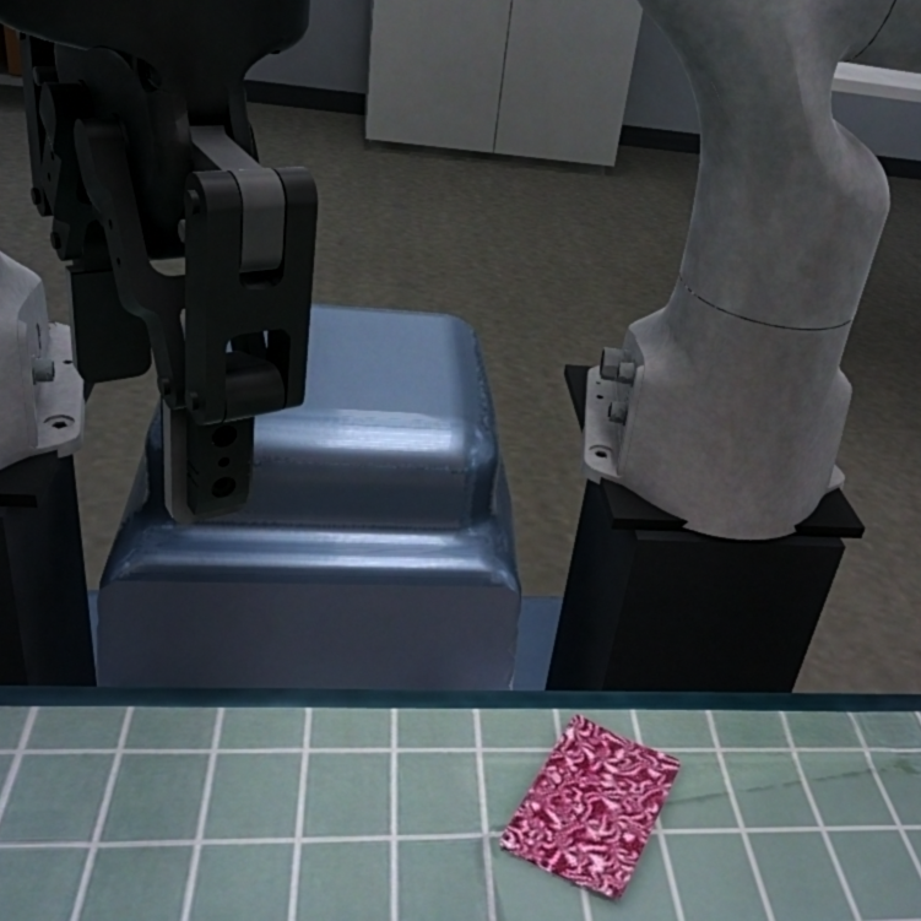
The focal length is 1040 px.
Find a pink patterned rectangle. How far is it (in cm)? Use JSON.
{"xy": [570, 833], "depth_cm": 44.9}
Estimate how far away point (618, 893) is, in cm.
42.5
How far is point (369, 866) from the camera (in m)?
0.42
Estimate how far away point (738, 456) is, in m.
0.64
